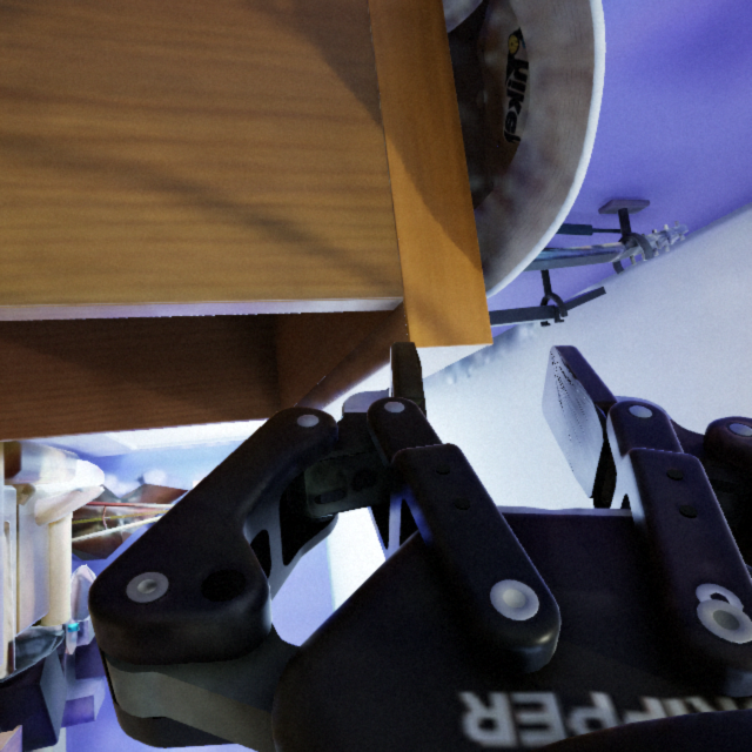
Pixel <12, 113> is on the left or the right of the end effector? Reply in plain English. Aligning the TCP with pixel <12, 113> requires a shift to the left.
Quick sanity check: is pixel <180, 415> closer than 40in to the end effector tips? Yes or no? yes
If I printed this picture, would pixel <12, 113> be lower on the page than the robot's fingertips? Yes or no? No.
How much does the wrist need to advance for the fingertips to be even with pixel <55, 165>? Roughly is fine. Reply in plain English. Along the tool axis, pixel <55, 165> sits beyond the tool tip by 4cm.
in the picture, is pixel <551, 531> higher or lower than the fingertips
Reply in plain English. In the picture, pixel <551, 531> appears lower than the fingertips.
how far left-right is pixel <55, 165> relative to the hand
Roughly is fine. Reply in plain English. For the fingers to line up with pixel <55, 165>, the hand should shift 13cm left.
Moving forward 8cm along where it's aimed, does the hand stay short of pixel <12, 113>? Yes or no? no
